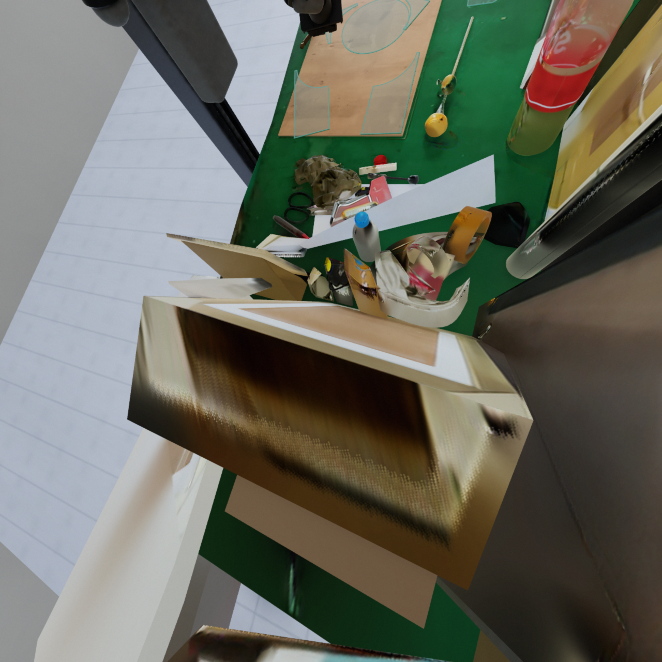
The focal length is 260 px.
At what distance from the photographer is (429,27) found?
670 millimetres

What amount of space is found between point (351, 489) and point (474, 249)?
45.1cm

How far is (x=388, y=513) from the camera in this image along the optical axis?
0.187 meters

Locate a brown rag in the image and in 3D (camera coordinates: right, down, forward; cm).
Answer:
(320, 170), at (-2.5, -39.1, 64.3)

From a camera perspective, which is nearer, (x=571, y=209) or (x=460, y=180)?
(x=571, y=209)

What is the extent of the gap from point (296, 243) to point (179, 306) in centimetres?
43.6

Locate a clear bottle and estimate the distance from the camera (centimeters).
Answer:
(589, 22), 34.7 centimeters

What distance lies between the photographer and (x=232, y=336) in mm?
217

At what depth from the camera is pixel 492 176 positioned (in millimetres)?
447

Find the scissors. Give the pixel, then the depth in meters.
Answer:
(326, 210), 0.640 meters

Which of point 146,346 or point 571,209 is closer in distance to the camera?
point 146,346

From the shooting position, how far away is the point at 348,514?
0.644 feet

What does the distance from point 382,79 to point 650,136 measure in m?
0.632

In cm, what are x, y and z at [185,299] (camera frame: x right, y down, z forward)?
(-14.8, -3.2, 26.9)

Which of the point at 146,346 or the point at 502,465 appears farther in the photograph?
the point at 146,346

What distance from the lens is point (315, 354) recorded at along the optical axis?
0.643 feet

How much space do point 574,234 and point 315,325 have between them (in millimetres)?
400

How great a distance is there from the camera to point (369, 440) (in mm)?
188

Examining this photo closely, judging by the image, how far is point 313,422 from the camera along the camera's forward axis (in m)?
0.200

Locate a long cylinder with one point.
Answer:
(565, 222)

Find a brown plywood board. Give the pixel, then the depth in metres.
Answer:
(319, 68), 0.738 metres

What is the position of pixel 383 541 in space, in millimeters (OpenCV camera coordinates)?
(38, 151, 190)

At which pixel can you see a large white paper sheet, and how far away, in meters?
(453,189), 0.467 meters
